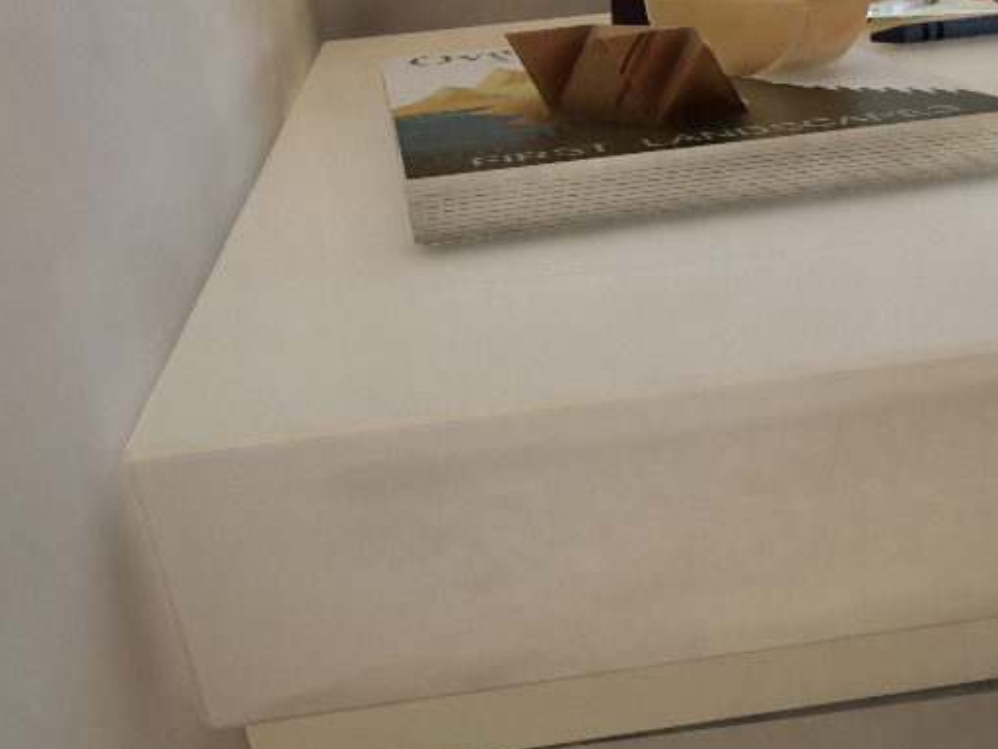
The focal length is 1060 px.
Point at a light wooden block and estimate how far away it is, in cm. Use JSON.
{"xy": [796, 35], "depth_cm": 30.8}
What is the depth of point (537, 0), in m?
0.59
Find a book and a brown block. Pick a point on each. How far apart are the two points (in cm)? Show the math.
Book: at (471, 133), depth: about 28.2 cm
Brown block: at (652, 71), depth: about 27.6 cm
Gap in the image plane: about 5.0 cm
Depth gap = 28.2 - 27.6 = 0.6 cm
Distance = sqrt(gap in the image plane^2 + depth gap^2) = sqrt(5.0^2 + 0.6^2) = 5.0 cm
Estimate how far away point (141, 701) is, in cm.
17.5
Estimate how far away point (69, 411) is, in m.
0.16
